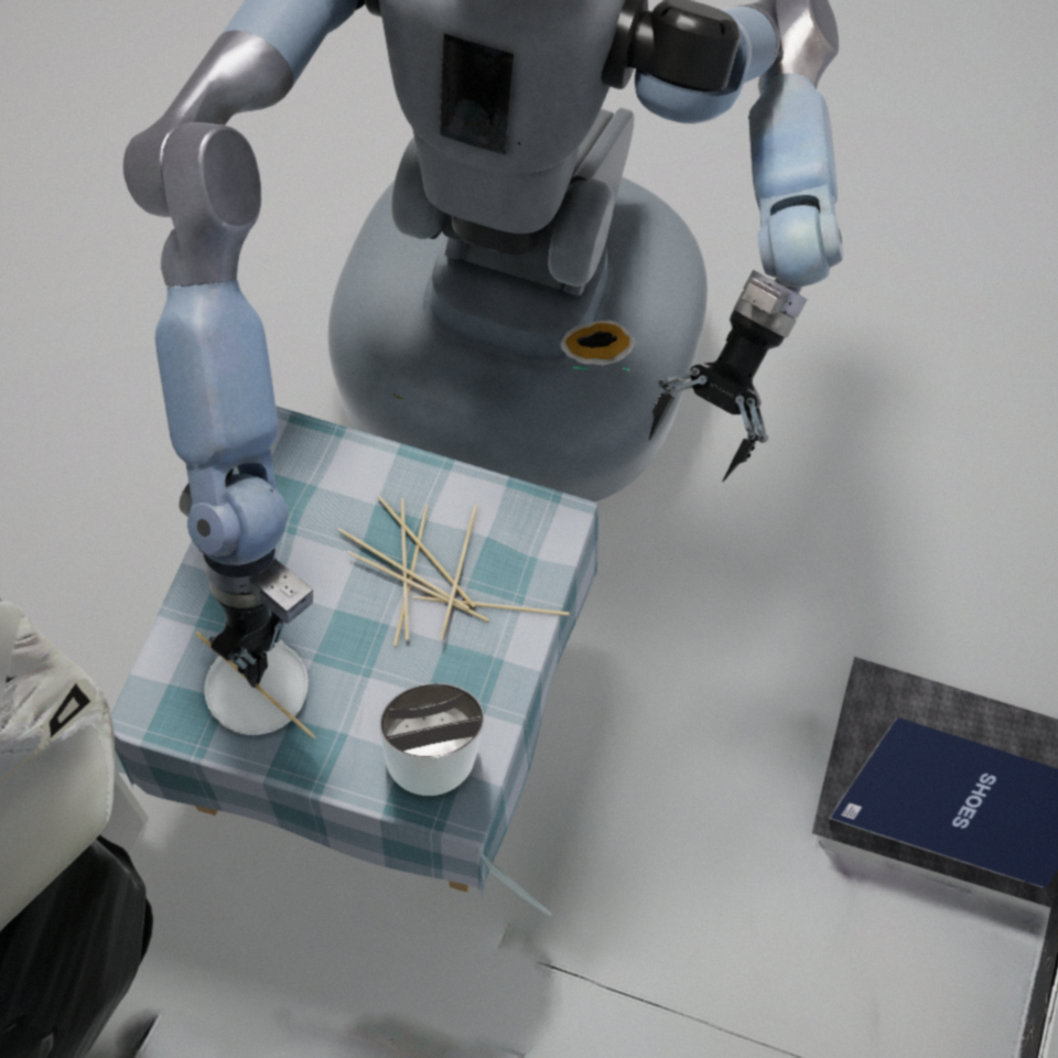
**The white container — how wide is it in reality (metres)?**
0.11

**Which one is farther, camera-wise: the white container or the navy shoe box?**
navy shoe box

